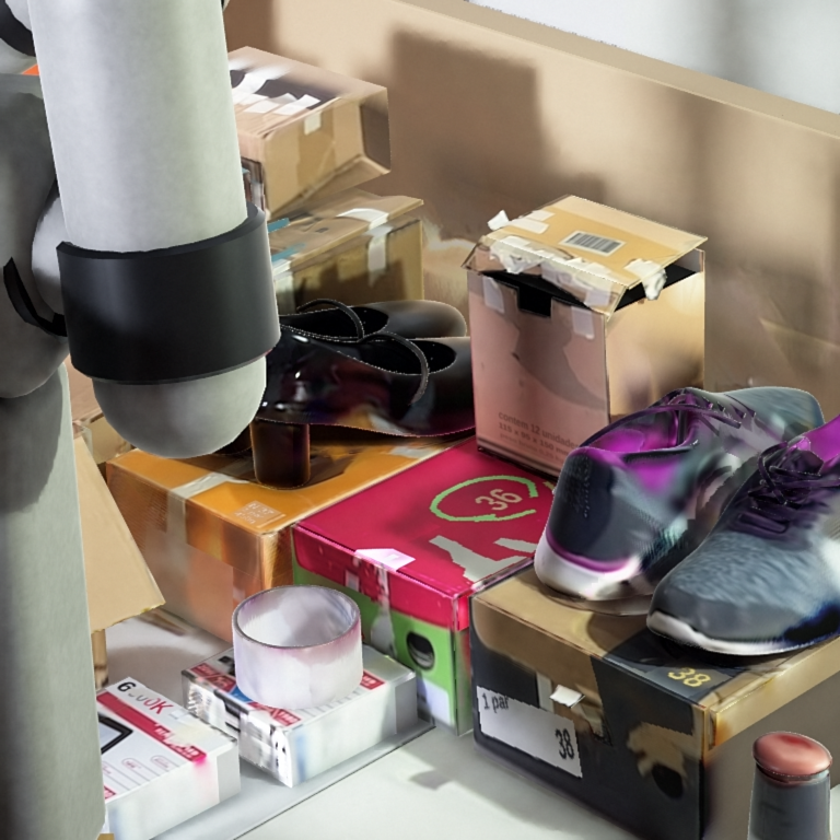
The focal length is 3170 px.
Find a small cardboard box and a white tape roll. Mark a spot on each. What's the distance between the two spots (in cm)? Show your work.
Small cardboard box: at (603, 340), depth ≈ 198.9 cm
White tape roll: at (279, 665), depth ≈ 193.7 cm
Offset across the image ≈ 28.4 cm
Depth offset = 198.9 − 193.7 = 5.2 cm
Total distance = √(offset across the image² + depth offset²) = √(28.4² + 5.2²) = 28.9 cm
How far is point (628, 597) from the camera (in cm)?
191.1
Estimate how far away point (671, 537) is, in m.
1.912
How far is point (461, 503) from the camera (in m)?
2.054
